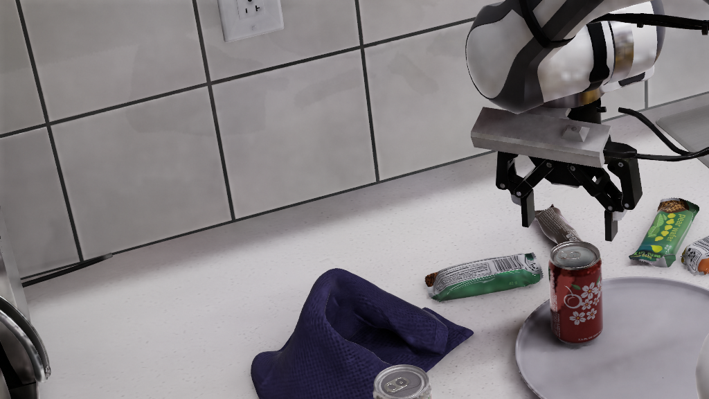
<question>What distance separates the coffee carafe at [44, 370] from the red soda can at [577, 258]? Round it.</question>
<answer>0.6 m</answer>
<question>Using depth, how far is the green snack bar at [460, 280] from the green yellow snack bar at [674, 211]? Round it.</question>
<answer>0.3 m</answer>
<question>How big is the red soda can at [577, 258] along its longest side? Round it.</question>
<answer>0.1 m</answer>
